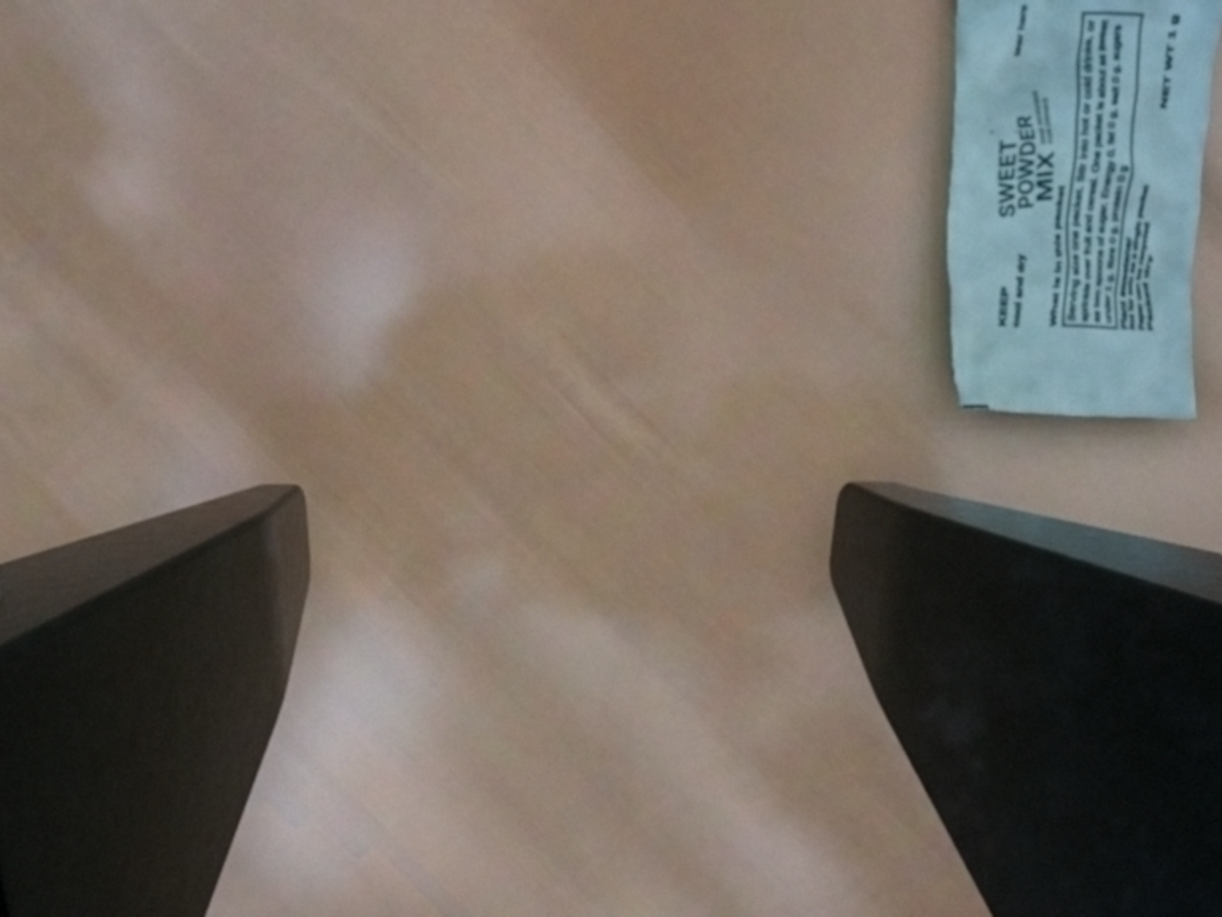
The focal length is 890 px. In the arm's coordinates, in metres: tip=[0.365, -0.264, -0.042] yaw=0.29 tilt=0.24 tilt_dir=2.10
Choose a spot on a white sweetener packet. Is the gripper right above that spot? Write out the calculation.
White sweetener packet: pixel (1050, 118)
Where the gripper would land: (568, 487)
Offset right in the picture ≈ 0.061 m
Offset up in the picture ≈ 0.048 m
Picture right, in the arm's axes = (cos(yaw), sin(yaw)) = (cos(0.29), sin(0.29)) = (0.958, 0.286)
Picture up, in the arm's axes = (-sin(yaw), cos(yaw)) = (-0.286, 0.958)
Move = offset right × picture right + offset up × picture up = 0.061 × (0.958, 0.286) + 0.048 × (-0.286, 0.958) = (0.045, 0.063) m
New position = tip + move = (0.365, -0.264) + (0.045, 0.063) = (0.410, -0.201) m
Length of the move = √(0.045² + 0.063²) = 0.077 m
Lined up (within 0.02 m)? 0.077 ≥ 0.02, so no
